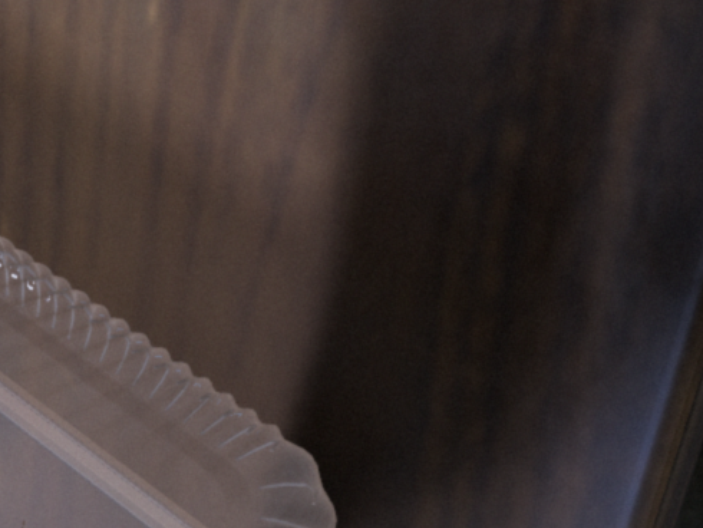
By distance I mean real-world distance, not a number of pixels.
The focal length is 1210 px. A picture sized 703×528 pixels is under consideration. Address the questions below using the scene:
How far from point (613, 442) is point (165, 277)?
2.54 inches

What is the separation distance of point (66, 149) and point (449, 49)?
6.2 centimetres

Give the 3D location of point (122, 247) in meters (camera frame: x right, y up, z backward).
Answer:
(-0.033, 0.002, -0.172)

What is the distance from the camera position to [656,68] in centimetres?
12.9

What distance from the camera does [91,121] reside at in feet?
0.55

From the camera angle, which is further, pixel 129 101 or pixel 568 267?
pixel 129 101

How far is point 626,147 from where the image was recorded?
0.436ft

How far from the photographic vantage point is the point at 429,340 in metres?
0.15

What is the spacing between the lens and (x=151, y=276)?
17.1 cm

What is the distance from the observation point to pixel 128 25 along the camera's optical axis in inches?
6.22

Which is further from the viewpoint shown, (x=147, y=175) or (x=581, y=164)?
(x=147, y=175)

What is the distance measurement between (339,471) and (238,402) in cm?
1.7

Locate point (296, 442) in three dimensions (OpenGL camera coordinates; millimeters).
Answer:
(-8, -25, -169)

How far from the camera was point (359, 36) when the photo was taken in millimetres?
143

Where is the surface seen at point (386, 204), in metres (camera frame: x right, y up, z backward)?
(0.004, 0.007, -0.149)

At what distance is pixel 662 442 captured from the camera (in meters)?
0.14

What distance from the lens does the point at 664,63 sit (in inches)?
5.04

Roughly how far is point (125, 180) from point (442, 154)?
0.05 m

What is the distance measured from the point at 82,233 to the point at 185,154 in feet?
0.08

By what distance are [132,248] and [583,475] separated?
6.8 centimetres
